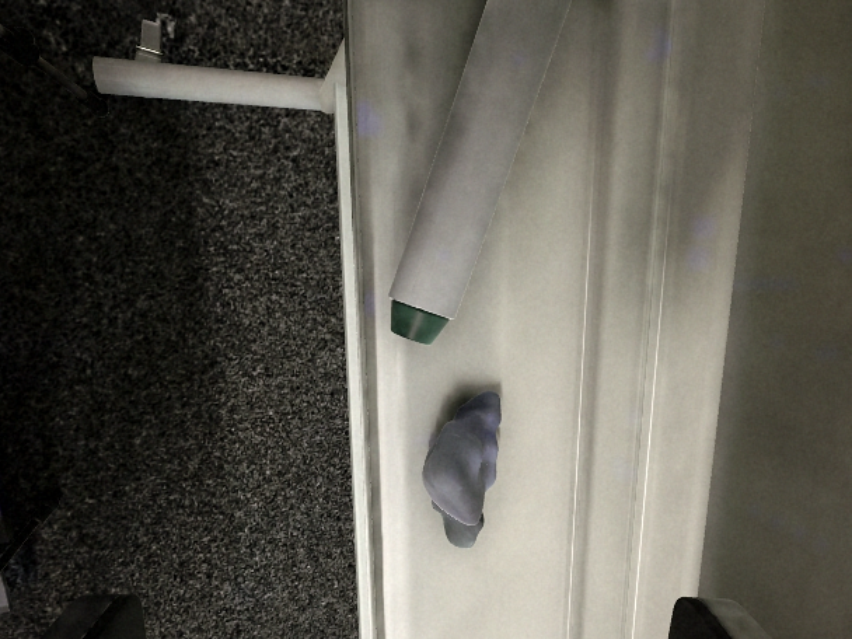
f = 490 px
Along its own axes, the gripper should go toward the green capped white marker located at (442, 268) by 0.009 metres right and 0.046 metres up.
The gripper is lined up with the spot at (657, 346) once it moves 0.065 metres right and 0.025 metres up.
In the plane normal to the approach direction, the tool must move to align with the spot at (412, 73) by 0.002 metres right and 0.092 metres up.
Moving straight along its axis, the tool tip reaches the level of the green capped white marker located at (442, 268) after 0.053 metres.
The fingertips would draw level with the spot at (412, 73) after a forward move of 0.071 metres.
